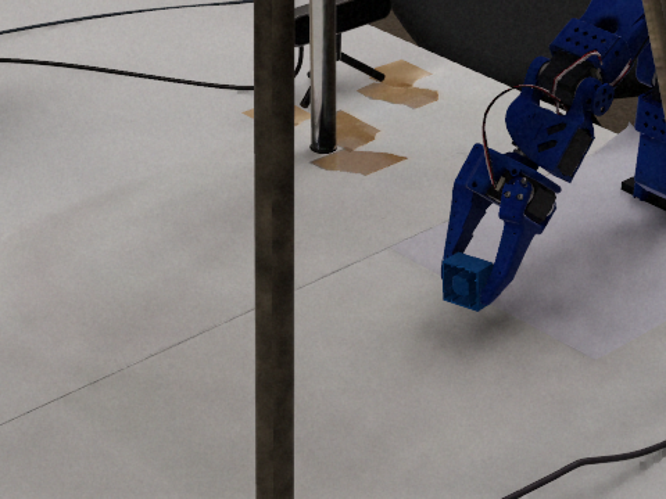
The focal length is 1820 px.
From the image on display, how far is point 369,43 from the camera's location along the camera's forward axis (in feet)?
5.83

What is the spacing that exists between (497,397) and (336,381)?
11.2 centimetres

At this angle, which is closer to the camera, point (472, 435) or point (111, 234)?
point (472, 435)

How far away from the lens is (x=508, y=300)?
1371 millimetres

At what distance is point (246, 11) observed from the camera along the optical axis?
1838 mm

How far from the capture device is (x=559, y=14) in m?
2.48

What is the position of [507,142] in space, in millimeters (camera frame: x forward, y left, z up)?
(1600, -153, 94)

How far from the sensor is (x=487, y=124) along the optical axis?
64.19 inches

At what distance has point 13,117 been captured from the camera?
5.308ft

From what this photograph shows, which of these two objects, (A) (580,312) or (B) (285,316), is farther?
(A) (580,312)

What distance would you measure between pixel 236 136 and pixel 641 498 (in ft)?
1.89

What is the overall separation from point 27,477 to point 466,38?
1.37 m

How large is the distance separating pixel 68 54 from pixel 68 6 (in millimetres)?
119

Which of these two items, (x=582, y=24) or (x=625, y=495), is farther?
(x=582, y=24)

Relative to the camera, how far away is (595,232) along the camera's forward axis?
1.47 meters

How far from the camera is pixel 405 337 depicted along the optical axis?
1323mm

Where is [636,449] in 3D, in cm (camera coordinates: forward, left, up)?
(121.1, -20.2, -13.3)

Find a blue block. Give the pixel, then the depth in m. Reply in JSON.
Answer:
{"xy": [466, 286], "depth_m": 1.304}
